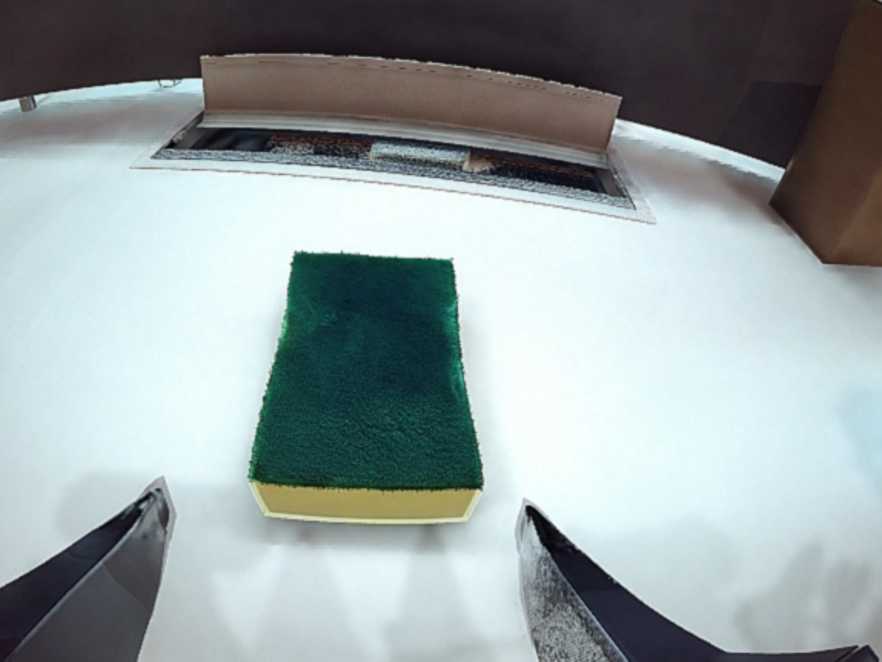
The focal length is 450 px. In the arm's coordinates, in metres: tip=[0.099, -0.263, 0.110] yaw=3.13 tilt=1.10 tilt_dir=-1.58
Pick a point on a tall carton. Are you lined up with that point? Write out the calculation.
Tall carton: pixel (862, 186)
Going straight down, the gripper lands at: (347, 562)
Gap right in the picture ≈ 0.387 m
Gap up in the picture ≈ 0.188 m
Picture right, in the arm's axes = (cos(yaw), sin(yaw)) = (cos(3.13), sin(3.13)) = (-1.000, 0.012)
Picture up, in the arm's axes = (-sin(yaw), cos(yaw)) = (-0.012, -1.000)
Move = gap right × picture right + gap up × picture up = 0.387 × (-1.000, 0.012) + 0.188 × (-0.012, -1.000) = (-0.389, -0.183) m
New position = tip + move = (0.099, -0.263) + (-0.389, -0.183) = (-0.290, -0.446) m
Distance to move = √((-0.389)² + (-0.183)²) = 0.430 m
Lined up (within 0.02 m)? 0.430 ≥ 0.02, so no
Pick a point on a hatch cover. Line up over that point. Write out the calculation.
Hatch cover: pixel (584, 139)
Going straight down, the gripper lands at: (347, 562)
Gap right in the picture ≈ 0.177 m
Gap up in the picture ≈ 0.318 m
Picture right, in the arm's axes = (cos(yaw), sin(yaw)) = (cos(3.13), sin(3.13)) = (-1.000, 0.012)
Picture up, in the arm's axes = (-sin(yaw), cos(yaw)) = (-0.012, -1.000)
Move = gap right × picture right + gap up × picture up = 0.177 × (-1.000, 0.012) + 0.318 × (-0.012, -1.000) = (-0.181, -0.316) m
New position = tip + move = (0.099, -0.263) + (-0.181, -0.316) = (-0.082, -0.579) m
Distance to move = √((-0.181)² + (-0.316)²) = 0.364 m
Lined up before moving (within 0.02 m)? 0.364 ≥ 0.02, so no
